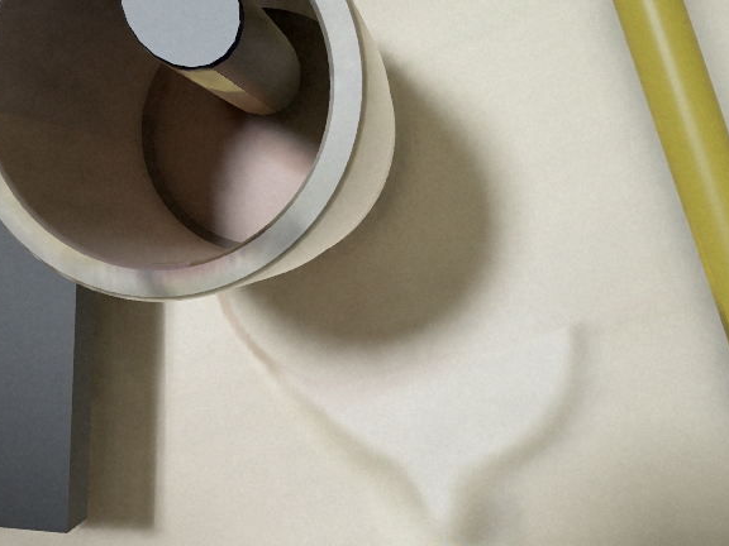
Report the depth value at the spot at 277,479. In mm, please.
315
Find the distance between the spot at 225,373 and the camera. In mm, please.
316
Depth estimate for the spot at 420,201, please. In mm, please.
307
